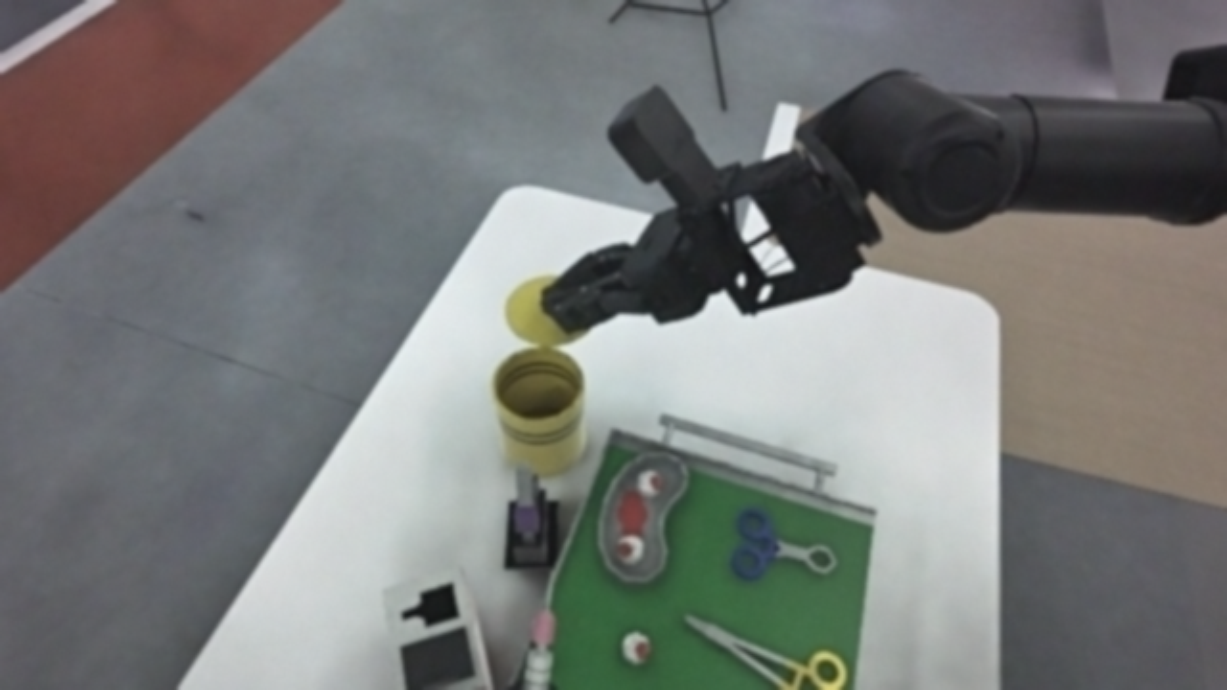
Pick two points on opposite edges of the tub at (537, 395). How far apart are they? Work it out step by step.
Physical size ≈ 7.9 cm
Opposite edges: (497, 413), (584, 413)
Apparent size = 584 - 497 = 87 px
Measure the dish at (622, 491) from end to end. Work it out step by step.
Physical size ≈ 12.0 cm
Opposite edges: (620, 584), (657, 452)
Apparent size = √((657 - 620)² + (584 - 452)²) = 137 px
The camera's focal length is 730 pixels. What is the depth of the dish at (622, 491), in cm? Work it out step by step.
Depth = focal length × physical size / apparent size = 730 × 12.0 / 137 = 63.9 cm
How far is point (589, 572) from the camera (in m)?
0.583
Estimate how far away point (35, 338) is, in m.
1.809
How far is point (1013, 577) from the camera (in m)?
1.469
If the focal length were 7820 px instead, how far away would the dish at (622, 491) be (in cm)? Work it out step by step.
Depth = focal length × physical size / apparent size = 7820 × 12.0 / 137 = 685.0 cm
